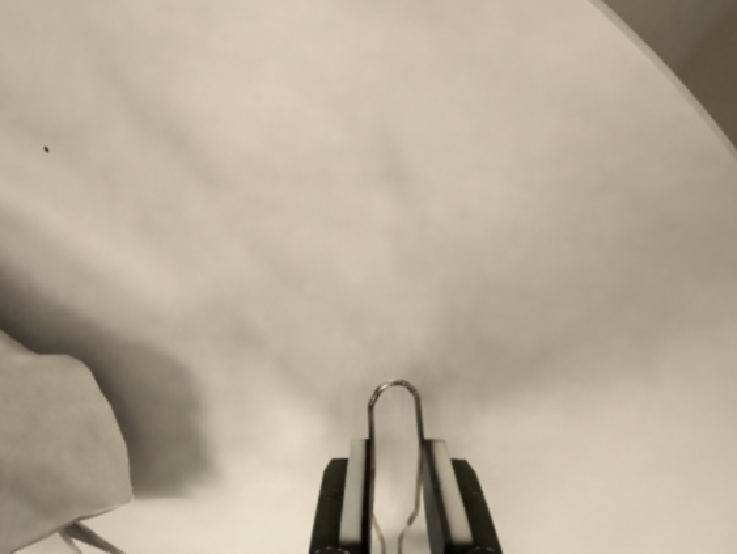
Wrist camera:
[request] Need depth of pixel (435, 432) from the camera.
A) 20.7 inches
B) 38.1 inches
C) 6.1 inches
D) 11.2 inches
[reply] C
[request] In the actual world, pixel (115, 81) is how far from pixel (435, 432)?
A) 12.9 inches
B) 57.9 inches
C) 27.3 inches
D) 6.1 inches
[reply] D
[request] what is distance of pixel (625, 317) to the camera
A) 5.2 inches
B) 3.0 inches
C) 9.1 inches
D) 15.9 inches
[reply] A
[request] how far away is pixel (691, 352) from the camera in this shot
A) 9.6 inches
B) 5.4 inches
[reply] B
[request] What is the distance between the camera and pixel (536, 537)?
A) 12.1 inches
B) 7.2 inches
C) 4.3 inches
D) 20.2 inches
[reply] B
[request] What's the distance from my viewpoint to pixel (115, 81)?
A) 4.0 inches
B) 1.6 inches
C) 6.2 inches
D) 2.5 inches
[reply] A
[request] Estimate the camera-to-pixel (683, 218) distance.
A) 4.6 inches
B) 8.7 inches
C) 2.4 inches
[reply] A
